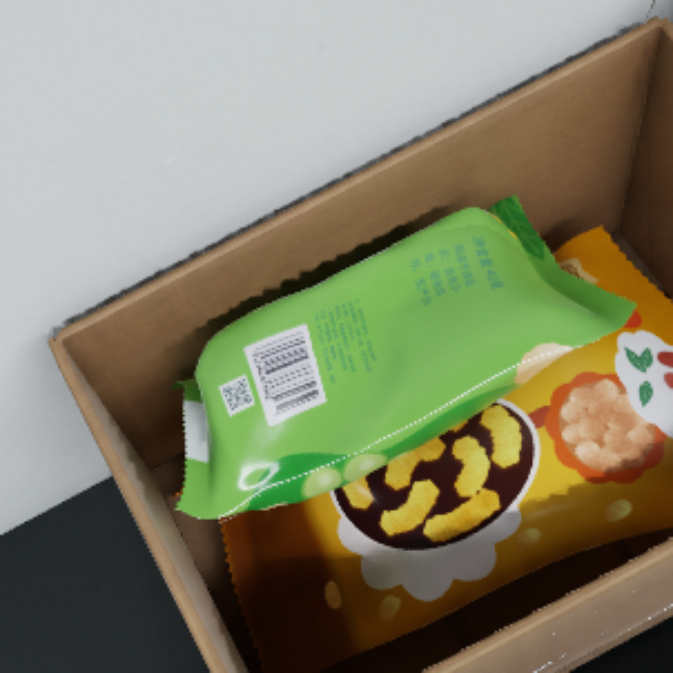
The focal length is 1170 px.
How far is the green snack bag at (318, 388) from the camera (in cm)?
52.4
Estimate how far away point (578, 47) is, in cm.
52.4
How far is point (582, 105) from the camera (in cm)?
53.7
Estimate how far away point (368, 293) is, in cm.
50.6
